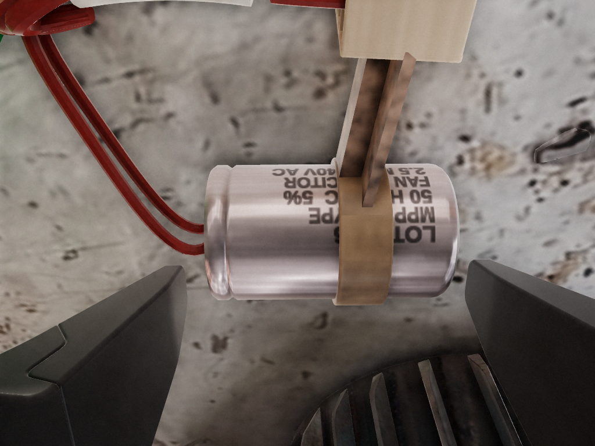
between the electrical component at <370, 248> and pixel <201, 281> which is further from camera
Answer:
pixel <201, 281>
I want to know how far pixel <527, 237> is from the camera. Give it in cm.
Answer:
12.7
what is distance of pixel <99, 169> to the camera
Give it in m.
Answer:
0.114
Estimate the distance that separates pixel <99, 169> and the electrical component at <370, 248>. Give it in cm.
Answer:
6.6
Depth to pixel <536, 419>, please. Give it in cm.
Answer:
8.6
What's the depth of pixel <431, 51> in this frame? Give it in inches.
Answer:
2.9
